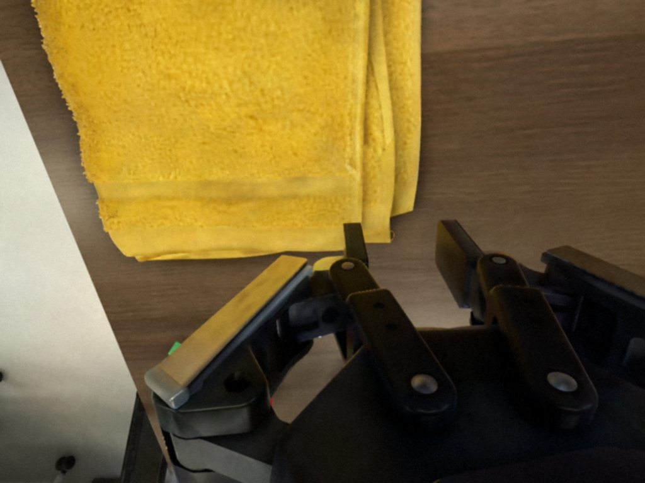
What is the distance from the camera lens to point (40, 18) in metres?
0.19

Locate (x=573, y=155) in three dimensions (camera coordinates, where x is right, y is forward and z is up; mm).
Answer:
(137, 215, 47)

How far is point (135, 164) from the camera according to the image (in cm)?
20.7

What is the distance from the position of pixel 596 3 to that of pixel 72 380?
1657 mm

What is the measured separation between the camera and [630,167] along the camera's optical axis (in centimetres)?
21.5

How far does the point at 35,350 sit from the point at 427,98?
61.62 inches

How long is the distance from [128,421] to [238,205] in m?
1.55

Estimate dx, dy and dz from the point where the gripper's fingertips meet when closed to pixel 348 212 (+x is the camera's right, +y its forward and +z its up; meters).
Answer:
(-0.019, 0.042, 0.015)

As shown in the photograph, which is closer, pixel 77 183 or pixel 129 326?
pixel 77 183

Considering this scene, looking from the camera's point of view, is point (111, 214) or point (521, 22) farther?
point (111, 214)

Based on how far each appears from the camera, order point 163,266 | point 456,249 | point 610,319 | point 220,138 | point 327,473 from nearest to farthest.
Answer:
point 327,473, point 610,319, point 456,249, point 220,138, point 163,266

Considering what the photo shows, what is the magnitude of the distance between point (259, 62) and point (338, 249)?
0.346 feet

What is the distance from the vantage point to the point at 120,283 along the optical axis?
0.28 metres

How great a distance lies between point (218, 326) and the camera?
9.3 cm

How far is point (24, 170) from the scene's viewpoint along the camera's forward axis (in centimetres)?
102.0

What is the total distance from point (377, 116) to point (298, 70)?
4.5 centimetres

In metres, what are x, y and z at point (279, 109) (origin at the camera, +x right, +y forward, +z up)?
(-0.021, 0.195, 0.066)

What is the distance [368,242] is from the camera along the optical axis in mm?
245

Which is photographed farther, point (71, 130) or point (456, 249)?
point (71, 130)

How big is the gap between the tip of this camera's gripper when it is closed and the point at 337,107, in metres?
0.07

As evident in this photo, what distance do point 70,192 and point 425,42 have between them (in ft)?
0.74

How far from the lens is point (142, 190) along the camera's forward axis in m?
0.22

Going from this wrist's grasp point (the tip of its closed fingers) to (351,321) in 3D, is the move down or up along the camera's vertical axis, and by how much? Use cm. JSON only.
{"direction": "down", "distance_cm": 2.1}

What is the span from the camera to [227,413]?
7.8 cm

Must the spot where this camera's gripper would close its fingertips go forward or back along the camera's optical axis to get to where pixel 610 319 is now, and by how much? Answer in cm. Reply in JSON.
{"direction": "back", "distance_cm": 5.8}

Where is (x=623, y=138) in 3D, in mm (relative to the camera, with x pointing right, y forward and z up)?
(161, 209, 55)

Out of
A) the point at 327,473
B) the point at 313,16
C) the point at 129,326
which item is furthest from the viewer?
the point at 129,326
